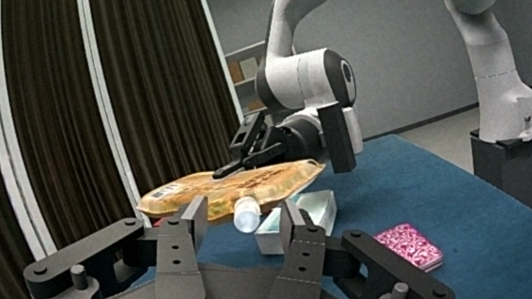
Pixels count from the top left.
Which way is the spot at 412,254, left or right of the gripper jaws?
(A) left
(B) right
B
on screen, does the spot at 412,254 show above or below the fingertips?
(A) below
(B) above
A
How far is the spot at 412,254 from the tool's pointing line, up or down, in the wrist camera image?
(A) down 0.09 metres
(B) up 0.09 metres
A
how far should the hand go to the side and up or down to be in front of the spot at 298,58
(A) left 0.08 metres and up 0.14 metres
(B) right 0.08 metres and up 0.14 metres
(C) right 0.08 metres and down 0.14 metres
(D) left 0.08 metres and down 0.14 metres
B
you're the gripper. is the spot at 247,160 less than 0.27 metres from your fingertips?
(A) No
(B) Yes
B
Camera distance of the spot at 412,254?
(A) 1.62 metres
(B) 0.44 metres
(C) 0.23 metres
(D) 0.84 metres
C
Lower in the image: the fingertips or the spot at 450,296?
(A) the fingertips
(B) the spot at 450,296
B
